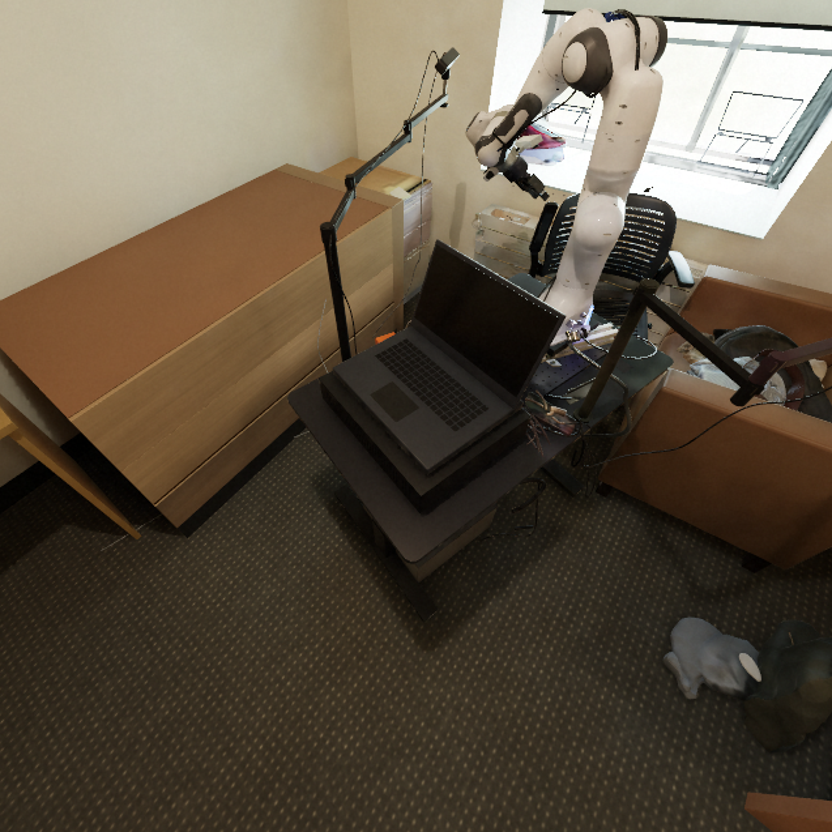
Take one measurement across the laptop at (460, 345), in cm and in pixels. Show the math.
Physical size ≈ 44.3 cm
Endpoints: (389, 434), (511, 282)
Size in pixels = √((511 - 389)² + (434 - 282)²) = 195 px
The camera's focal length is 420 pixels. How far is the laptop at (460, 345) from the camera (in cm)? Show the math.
Distance from the camera = focal length · physical size / size in pixels = 420 · 44.3 / 195 = 95.4 cm
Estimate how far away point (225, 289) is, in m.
1.48
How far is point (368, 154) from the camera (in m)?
2.54
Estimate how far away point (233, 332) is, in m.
1.42
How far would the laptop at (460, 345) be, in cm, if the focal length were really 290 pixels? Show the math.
Distance from the camera = focal length · physical size / size in pixels = 290 · 44.3 / 195 = 65.9 cm
